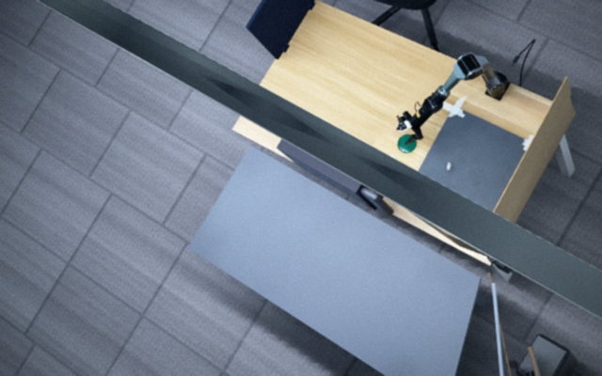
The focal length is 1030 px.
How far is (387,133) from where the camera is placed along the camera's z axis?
467.9cm

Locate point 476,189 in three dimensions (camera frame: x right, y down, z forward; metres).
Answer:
(0.764, 0.006, 4.482)

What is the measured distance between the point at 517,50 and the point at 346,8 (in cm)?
99.5

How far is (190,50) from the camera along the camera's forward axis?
8.913ft

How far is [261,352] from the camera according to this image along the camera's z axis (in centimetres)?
541.2

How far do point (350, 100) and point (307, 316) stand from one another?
3.345ft

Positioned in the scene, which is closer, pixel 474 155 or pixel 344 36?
pixel 474 155

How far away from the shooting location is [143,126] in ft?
19.626

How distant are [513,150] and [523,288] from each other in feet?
2.939

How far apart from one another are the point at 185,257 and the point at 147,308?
0.357m

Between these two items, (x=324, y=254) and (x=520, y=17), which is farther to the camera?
(x=520, y=17)

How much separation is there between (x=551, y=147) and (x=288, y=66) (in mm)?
1328

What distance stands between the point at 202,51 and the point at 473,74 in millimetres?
2230

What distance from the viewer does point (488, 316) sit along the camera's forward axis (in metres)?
5.080

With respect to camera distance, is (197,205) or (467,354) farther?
(197,205)

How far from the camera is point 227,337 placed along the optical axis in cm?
549.6

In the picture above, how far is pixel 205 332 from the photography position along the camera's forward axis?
5.544 meters

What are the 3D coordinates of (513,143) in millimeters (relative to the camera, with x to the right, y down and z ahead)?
(924, -195, 4479)

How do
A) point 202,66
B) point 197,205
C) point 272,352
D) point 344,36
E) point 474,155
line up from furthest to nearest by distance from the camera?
point 197,205 > point 272,352 > point 344,36 > point 474,155 > point 202,66

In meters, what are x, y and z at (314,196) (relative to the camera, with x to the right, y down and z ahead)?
(0.063, 0.041, 4.718)

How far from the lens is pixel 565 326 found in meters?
4.950

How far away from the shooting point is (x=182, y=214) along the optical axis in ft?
18.903

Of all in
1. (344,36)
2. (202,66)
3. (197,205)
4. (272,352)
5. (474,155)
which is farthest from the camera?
(197,205)
